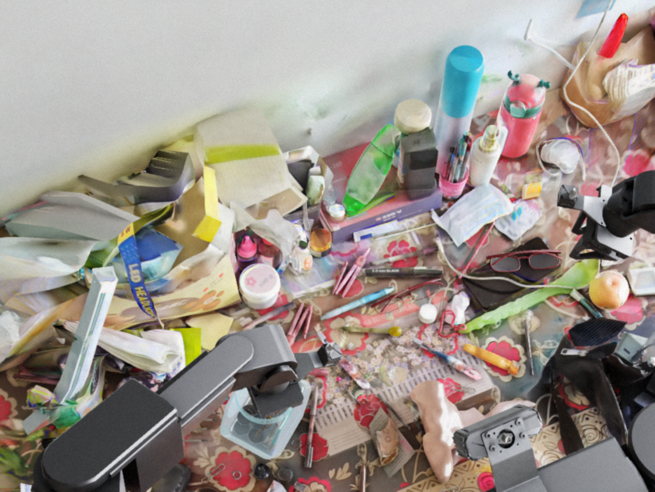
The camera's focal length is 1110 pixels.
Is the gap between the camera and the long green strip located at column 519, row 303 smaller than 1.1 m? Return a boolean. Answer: false
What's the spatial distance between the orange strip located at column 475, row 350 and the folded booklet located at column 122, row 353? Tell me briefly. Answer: 0.59 m or so.
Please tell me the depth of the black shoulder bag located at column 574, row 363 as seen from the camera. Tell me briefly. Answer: Roughly 1.81 m.
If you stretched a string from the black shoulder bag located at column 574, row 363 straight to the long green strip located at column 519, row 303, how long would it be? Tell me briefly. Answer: approx 0.16 m
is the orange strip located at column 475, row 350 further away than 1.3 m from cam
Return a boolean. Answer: true
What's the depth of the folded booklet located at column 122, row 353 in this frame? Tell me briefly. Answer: Estimated at 1.73 m.
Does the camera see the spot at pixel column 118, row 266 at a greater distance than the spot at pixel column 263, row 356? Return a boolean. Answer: true
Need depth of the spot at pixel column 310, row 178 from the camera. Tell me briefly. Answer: About 1.85 m from the camera.
